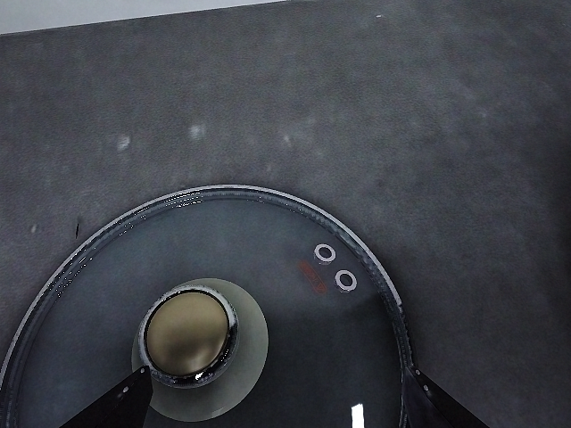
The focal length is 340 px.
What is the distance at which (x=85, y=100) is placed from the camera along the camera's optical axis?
327 mm

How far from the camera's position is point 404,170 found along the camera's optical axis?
10.89 inches

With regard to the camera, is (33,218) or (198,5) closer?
(33,218)

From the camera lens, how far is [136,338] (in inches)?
7.02

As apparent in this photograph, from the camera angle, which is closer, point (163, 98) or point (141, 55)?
point (163, 98)

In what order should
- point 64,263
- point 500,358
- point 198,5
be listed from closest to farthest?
1. point 500,358
2. point 64,263
3. point 198,5

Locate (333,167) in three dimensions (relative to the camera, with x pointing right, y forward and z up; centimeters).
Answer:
(3.9, 28.0, 3.8)

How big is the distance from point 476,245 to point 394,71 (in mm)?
193

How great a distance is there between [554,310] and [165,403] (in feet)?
0.773

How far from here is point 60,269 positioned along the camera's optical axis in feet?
0.738

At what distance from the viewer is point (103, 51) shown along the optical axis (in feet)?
1.200

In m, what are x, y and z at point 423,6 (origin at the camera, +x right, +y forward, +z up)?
(0.160, 0.399, 0.241)

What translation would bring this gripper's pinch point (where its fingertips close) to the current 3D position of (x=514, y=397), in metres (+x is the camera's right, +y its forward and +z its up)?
(0.132, 0.092, -0.055)

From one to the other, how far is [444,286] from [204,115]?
24.2 cm

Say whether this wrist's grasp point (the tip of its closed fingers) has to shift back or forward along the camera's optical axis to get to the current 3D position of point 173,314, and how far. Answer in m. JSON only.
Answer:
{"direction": "forward", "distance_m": 0.055}

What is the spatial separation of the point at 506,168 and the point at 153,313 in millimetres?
279

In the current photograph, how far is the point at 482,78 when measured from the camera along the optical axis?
0.333m

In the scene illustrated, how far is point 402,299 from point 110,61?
36.1 centimetres

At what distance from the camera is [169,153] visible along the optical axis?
290 millimetres

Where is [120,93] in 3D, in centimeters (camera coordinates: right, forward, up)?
(-15.9, 33.1, 11.7)

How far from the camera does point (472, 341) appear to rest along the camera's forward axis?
209mm

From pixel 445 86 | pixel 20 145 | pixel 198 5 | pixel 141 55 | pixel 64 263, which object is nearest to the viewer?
pixel 64 263

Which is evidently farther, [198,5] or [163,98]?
[198,5]

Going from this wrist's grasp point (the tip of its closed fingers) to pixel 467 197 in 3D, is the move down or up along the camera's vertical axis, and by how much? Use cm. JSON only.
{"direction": "up", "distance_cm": 6.1}

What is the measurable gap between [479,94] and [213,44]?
0.895ft

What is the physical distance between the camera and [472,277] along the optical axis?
0.753 ft

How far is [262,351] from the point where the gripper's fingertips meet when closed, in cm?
7.6
